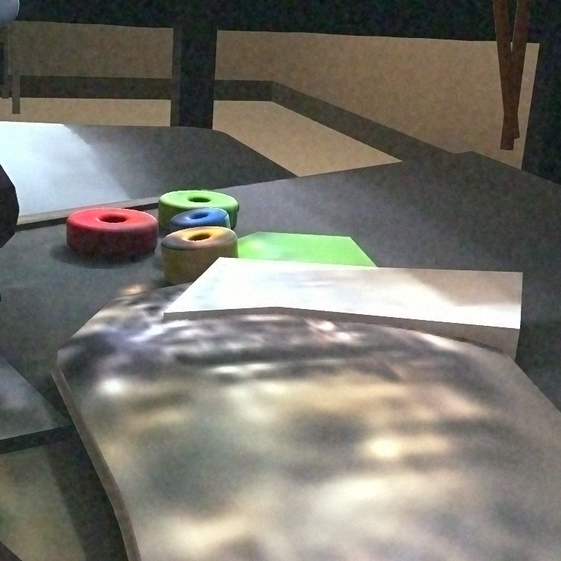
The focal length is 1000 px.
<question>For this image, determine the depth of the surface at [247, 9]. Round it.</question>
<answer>147 centimetres</answer>
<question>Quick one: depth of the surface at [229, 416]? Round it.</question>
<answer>22 centimetres</answer>
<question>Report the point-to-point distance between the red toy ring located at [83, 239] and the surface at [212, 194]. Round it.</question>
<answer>8 centimetres</answer>
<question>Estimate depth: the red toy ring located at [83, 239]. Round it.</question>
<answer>37 centimetres</answer>
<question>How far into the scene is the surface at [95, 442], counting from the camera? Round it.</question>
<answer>22 centimetres</answer>
